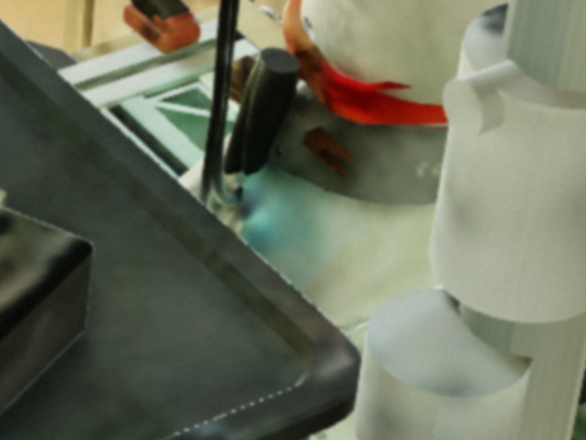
What depth would a depth sensor at the camera report for point [301, 125] (m)?
approx. 1.27 m
Work out how far point [260, 149] is from the camera's viewpoint. (Unit: m)
approx. 1.29 m
Of point [17, 17] and point [217, 353], which sits deeper in the scene?
point [17, 17]
Camera distance of point [425, 26] (m)?
approx. 1.23 m
Judging from the image, how far is point [425, 26] from point [431, 62] (m)?
approx. 0.02 m
distance camera point [251, 153]
(Unit: m)
approx. 1.29 m
